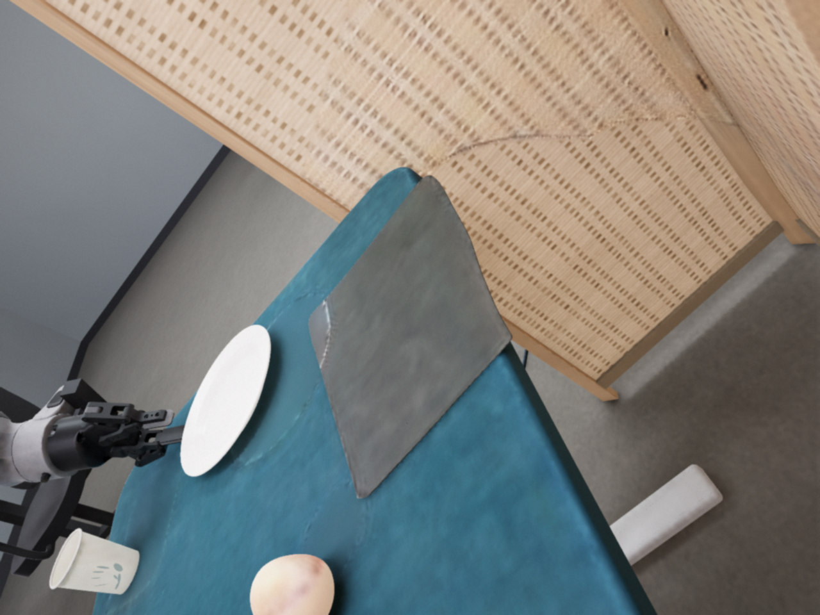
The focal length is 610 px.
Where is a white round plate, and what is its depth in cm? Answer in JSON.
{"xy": [232, 388], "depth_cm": 80.8}
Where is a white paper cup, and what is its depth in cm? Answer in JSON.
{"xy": [82, 554], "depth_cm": 73.7}
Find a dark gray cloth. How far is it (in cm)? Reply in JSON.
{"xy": [431, 302], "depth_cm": 55.3}
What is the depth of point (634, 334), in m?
1.15
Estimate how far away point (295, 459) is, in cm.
60.9
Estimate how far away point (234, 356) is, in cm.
83.8
